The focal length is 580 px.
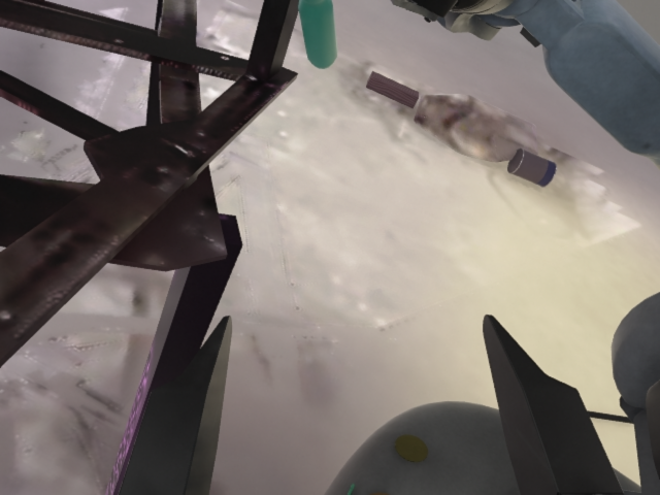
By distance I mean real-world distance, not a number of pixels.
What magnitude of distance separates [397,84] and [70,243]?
5.824 ft

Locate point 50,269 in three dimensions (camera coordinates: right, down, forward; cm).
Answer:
(-13.2, 1.0, 27.3)

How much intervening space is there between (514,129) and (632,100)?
4.639ft

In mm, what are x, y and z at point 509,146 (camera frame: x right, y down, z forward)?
(580, -324, 1867)

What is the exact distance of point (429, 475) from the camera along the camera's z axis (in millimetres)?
627

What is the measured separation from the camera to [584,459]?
115 mm

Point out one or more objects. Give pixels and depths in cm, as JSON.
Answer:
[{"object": "dark tin", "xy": [532, 162], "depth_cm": 183.1}, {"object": "dark wooden block", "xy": [390, 88], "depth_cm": 191.7}, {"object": "green handled screwdriver", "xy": [323, 37], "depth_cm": 38.3}]

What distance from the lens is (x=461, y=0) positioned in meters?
0.45

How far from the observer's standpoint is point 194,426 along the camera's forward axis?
121 millimetres

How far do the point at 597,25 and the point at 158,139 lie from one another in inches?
15.15

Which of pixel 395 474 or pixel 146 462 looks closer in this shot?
pixel 146 462

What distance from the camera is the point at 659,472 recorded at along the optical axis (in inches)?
14.25

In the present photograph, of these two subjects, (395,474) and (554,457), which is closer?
(554,457)

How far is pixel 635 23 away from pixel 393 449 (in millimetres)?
500

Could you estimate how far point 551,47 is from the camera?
1.719 feet

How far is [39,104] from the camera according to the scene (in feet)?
1.22

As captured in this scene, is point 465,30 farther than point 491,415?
No

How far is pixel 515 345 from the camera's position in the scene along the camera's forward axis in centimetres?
14.6
